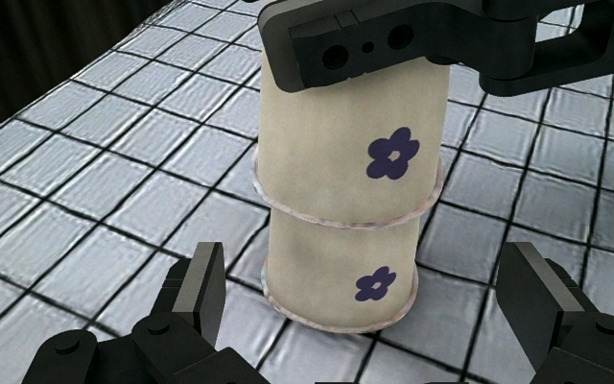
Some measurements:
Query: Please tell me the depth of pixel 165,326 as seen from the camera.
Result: The camera sees pixel 165,326 at a depth of 11.7 cm.
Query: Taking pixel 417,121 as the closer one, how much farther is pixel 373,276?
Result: The camera's distance to pixel 373,276 is greater than its distance to pixel 417,121 by 4.5 cm.
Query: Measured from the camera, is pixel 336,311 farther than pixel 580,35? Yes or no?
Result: Yes.
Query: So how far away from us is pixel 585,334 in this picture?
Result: The z-distance from the camera to pixel 585,334 is 11.7 cm.
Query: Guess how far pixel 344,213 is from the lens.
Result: The depth of pixel 344,213 is 17.6 cm.
